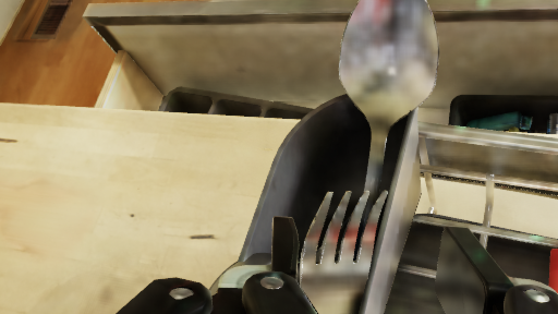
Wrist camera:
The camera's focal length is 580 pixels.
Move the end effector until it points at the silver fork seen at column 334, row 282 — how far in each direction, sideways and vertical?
0.5 centimetres to the left, 3.2 centimetres down.
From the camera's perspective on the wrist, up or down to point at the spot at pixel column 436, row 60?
Up.
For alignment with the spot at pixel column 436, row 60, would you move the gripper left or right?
Right.
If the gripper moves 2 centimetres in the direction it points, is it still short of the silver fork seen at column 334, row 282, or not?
Yes.
